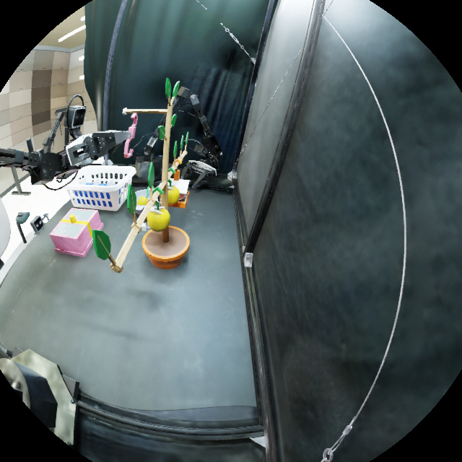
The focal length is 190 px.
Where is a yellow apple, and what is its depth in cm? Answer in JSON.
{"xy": [157, 226], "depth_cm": 33.0}
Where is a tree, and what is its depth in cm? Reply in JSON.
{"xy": [102, 251], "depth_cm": 13.8}
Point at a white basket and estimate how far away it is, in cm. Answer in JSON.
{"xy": [114, 190], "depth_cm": 50.8}
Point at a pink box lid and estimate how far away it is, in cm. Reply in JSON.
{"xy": [74, 234], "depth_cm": 37.7}
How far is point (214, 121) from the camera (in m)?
0.799
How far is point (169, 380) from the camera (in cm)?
24.8
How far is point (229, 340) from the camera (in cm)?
33.9
